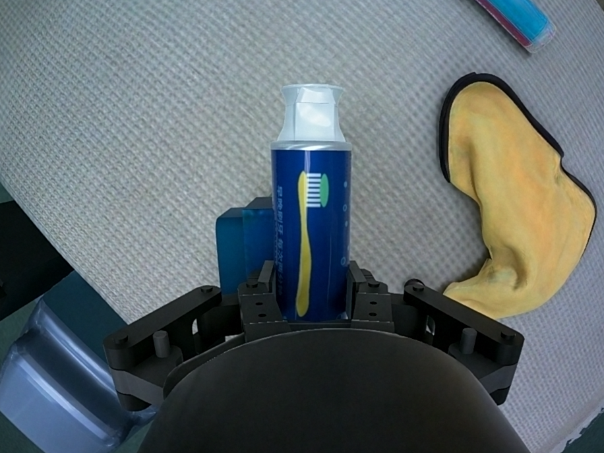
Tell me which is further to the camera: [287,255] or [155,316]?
[287,255]

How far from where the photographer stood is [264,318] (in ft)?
0.33

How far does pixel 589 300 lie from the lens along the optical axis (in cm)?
35.7

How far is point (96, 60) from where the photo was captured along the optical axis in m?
0.30

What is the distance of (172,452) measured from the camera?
33mm

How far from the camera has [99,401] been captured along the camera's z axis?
403 mm

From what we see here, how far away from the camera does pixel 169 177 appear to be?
1.067 ft

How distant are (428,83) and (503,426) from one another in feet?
1.10

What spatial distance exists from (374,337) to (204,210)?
0.30 metres

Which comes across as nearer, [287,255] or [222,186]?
[287,255]

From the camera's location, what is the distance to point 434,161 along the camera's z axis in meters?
0.32

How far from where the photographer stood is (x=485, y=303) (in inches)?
11.73

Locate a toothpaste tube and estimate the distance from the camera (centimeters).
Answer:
(304, 221), 14.9 centimeters

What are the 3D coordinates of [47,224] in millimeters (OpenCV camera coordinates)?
(-299, -4, 328)

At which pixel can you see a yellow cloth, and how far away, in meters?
(504,165), 0.294 meters

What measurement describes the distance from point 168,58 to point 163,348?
11.98 inches

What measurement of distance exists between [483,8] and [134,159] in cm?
40.6

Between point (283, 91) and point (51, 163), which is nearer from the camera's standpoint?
point (283, 91)

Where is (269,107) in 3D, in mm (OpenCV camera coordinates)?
(-31, -113, 313)
